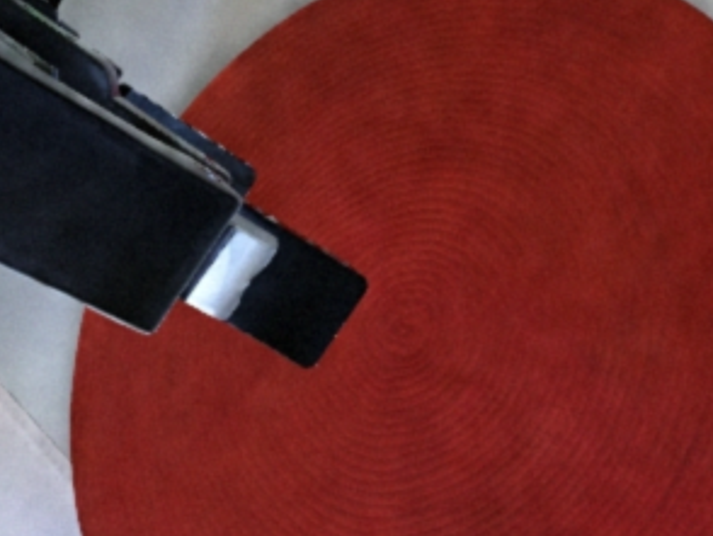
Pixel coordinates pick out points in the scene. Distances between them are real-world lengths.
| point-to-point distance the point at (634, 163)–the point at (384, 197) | 12cm |
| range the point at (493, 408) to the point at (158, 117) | 29cm |
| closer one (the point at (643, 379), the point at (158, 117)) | the point at (158, 117) |
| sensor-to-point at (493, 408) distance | 57cm |
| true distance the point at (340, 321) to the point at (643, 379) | 30cm |
